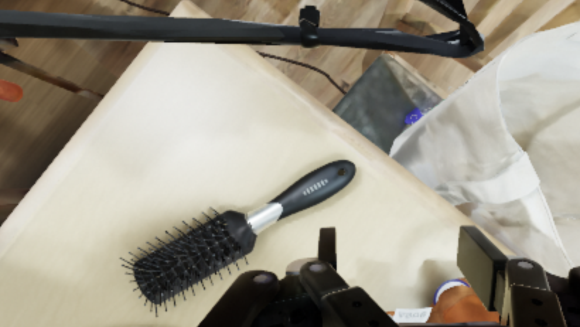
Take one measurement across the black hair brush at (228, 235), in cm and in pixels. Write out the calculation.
True span ≈ 22.2 cm
Opposite edges: (133, 290), (353, 164)
Apparent span = √((353 − 133)² + (290 − 164)²) = 254 px
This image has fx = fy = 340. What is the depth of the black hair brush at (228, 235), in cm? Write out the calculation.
Depth = focal length × true span ÷ apparent span = 340 × 22.2 ÷ 254 = 29.7 cm
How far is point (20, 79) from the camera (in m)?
1.081
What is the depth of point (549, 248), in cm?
32.1
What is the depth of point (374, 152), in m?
0.334
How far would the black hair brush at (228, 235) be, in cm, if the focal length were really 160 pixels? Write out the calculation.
Depth = focal length × true span ÷ apparent span = 160 × 22.2 ÷ 254 = 14.0 cm
